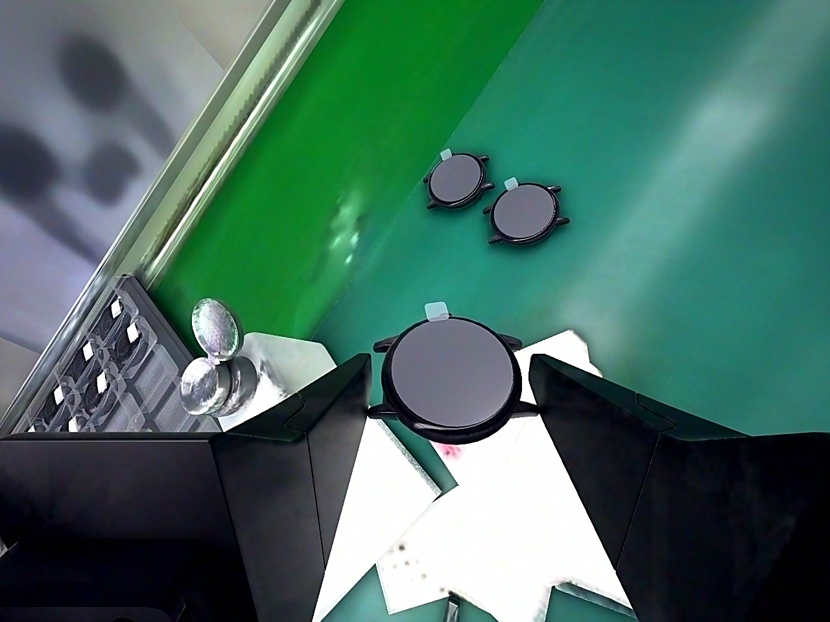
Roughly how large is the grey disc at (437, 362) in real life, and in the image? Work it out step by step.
True span ≈ 3.8 cm
Edges: (402, 339), (502, 406)
Span in the image = √((502 − 402)² + (406 − 339)²) = 120 px
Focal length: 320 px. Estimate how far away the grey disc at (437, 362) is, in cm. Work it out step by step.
Distance = focal length × true span ÷ span in the image = 320 × 3.8 ÷ 120 = 10.1 cm
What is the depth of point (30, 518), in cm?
3.8
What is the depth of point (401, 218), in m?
0.270
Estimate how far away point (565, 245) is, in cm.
21.6
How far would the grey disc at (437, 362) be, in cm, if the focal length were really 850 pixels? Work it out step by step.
Distance = focal length × true span ÷ span in the image = 850 × 3.8 ÷ 120 = 26.9 cm
